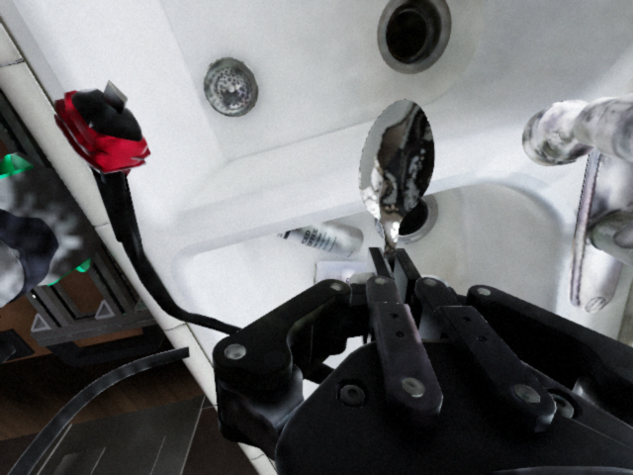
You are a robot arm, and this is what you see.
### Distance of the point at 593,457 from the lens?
Close to 2.5 in.

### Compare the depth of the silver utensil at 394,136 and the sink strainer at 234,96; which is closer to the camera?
The silver utensil, I think.

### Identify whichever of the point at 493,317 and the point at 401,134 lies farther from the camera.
I think the point at 401,134.

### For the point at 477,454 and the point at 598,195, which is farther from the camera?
The farther one is the point at 598,195.

